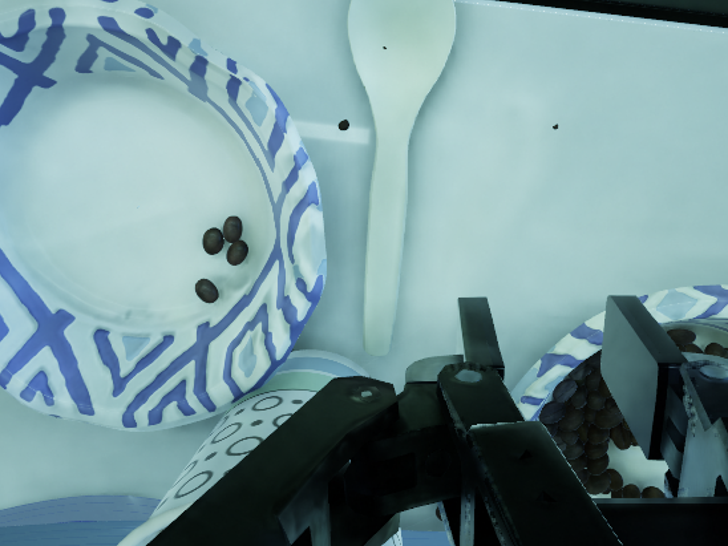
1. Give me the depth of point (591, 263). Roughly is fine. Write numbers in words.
Twenty-six centimetres
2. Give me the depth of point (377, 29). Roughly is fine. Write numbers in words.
Twenty-four centimetres
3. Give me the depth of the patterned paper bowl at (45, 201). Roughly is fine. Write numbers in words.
Twenty-seven centimetres
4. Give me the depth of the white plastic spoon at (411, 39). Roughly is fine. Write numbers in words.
Twenty-four centimetres
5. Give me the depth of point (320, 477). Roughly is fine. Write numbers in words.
Ten centimetres
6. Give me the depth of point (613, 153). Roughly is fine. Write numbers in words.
Twenty-five centimetres
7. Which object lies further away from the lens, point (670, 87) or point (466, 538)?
Point (670, 87)
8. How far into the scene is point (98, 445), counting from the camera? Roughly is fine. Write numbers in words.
Thirty-one centimetres
